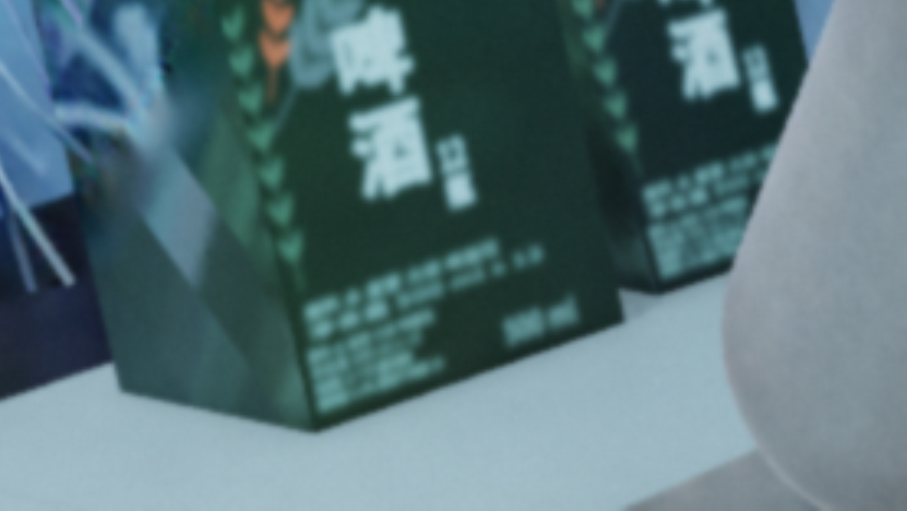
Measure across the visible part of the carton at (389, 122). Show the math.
Real size ≈ 33.6 cm
Edges: (75, 191), (572, 83)
Apparent size = √((572 - 75)² + (191 - 83)²) = 509 px
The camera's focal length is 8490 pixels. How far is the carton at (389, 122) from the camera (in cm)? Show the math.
Depth = focal length · real size / apparent size = 8490 · 33.6 / 509 = 560.4 cm
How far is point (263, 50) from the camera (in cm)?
524.1
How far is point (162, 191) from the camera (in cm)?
535.9
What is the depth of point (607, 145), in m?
5.40
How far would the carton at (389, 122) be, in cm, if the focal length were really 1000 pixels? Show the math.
Depth = focal length · real size / apparent size = 1000 · 33.6 / 509 = 66.0 cm
